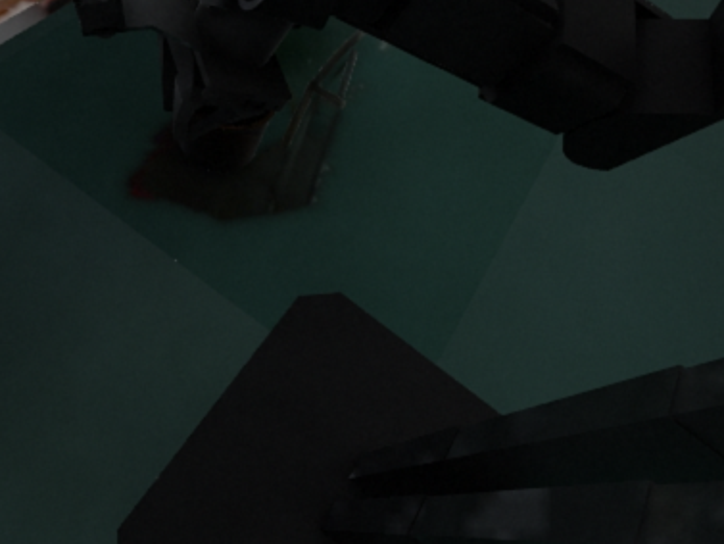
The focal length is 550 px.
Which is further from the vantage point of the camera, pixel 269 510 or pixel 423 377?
pixel 423 377

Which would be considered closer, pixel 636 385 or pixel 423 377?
pixel 636 385

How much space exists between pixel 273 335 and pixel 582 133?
699mm

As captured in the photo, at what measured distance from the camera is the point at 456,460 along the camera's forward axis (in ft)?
2.140

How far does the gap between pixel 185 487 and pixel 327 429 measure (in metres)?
0.253

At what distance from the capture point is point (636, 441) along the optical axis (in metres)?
0.431

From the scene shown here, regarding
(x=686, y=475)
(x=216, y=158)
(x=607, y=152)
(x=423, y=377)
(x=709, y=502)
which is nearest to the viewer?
(x=709, y=502)

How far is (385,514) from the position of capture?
28.10 inches

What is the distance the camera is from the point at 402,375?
3.536 ft

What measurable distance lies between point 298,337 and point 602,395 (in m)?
0.646

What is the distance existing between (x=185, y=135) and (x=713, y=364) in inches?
16.42

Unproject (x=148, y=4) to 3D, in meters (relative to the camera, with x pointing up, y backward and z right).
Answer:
(0.164, -0.330, -0.132)

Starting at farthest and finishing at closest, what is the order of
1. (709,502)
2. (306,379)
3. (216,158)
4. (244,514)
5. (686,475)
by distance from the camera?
(216,158), (306,379), (244,514), (686,475), (709,502)

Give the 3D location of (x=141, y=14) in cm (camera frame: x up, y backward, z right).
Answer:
(15.6, -32.4, -13.4)

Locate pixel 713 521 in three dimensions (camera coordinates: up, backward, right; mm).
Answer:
(-134, -309, 189)

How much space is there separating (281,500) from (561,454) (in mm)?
556

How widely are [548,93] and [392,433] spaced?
2.480 feet

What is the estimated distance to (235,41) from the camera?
346mm

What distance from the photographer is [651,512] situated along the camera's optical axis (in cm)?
35.0

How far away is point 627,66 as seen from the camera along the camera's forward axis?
407 millimetres

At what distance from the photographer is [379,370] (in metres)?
1.066

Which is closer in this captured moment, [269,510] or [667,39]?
[667,39]

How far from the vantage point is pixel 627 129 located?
0.445 meters
